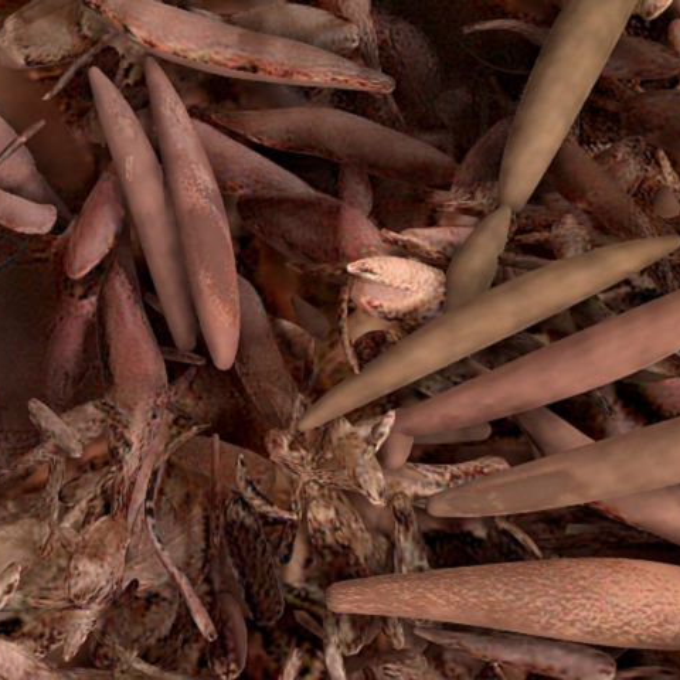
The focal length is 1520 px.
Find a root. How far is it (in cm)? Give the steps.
Location: (655, 608)
Edge pixels: (515, 631), (520, 561)
Span in the image = √((520 − 515)² + (631 − 561)²) = 70 px
Real span ≈ 1.8 cm
Depth = focal length × real span / span in the image = 1520 × 1.8 / 70 = 39.1 cm
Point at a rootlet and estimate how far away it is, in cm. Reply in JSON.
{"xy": [204, 622], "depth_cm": 41.5}
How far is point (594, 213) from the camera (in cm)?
45.0
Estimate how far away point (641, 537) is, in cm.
41.8
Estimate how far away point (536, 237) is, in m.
0.445
